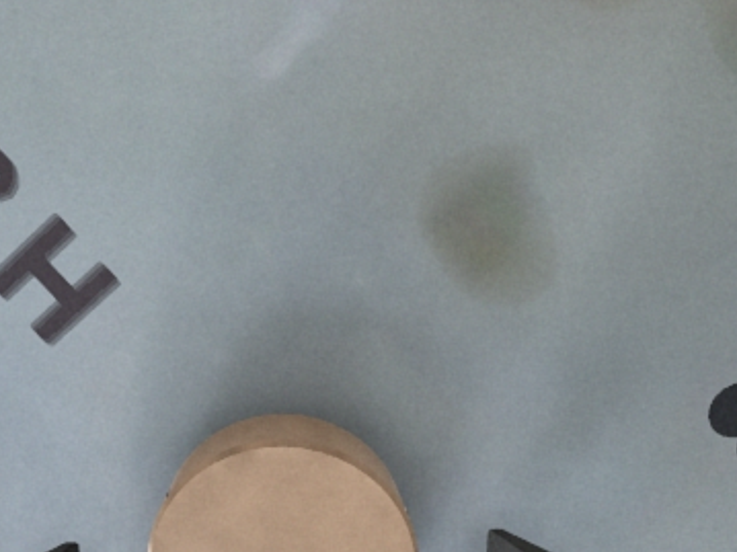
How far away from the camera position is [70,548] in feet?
0.228

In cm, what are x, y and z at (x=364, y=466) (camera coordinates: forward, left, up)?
(8.2, 0.4, -4.0)

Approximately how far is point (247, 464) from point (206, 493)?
0.010m

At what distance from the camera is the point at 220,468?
0.075 metres

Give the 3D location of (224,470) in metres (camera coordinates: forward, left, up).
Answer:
(0.075, 0.031, -0.041)

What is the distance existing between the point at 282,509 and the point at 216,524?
0.045ft

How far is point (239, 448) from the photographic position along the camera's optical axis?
0.249ft

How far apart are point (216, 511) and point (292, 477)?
1.7cm

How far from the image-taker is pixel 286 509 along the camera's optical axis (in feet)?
0.257

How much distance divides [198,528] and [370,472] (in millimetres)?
37

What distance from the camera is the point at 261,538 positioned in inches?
3.06

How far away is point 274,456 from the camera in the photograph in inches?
3.03

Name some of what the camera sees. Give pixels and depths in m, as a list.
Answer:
- round tan disc (247,544): 0.077 m

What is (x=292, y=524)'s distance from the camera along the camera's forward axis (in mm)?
79

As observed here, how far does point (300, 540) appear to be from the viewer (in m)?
0.080
